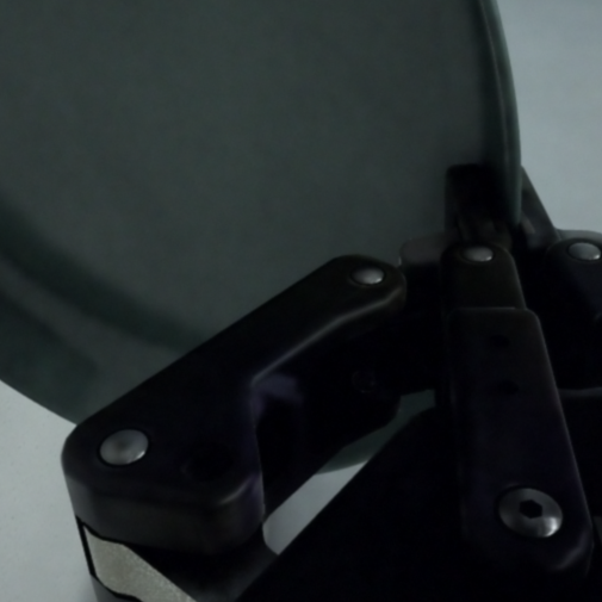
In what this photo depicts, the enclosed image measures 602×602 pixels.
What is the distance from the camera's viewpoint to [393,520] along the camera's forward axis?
8.3cm

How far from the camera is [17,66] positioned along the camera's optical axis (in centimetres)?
21.7

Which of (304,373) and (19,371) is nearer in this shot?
(304,373)

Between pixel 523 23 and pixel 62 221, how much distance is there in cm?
111.3

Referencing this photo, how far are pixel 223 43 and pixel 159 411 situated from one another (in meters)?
0.11

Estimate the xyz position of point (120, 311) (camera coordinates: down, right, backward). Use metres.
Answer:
(0.004, -0.062, -0.272)

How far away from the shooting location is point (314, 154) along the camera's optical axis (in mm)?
188

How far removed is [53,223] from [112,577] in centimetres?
18.3

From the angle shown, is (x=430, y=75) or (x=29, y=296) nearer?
(x=430, y=75)

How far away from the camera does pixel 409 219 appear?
0.19 metres

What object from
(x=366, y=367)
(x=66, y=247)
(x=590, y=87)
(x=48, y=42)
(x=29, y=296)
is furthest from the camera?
(x=590, y=87)

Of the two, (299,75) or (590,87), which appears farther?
(590,87)

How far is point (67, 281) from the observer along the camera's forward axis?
27.6 centimetres

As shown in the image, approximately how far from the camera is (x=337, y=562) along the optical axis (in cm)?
7.9

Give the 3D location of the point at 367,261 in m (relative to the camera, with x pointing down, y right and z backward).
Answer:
(-0.006, 0.011, -0.124)

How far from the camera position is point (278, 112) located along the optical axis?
0.606 feet

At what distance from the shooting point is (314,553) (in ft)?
0.26

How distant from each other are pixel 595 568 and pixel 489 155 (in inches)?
3.97

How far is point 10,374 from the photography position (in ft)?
0.92

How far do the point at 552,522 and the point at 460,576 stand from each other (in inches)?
0.41

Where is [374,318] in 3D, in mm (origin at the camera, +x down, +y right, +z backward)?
(3, 11, -116)

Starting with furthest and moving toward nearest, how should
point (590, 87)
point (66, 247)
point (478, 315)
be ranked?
1. point (590, 87)
2. point (66, 247)
3. point (478, 315)

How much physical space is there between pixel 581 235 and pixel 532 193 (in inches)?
0.55
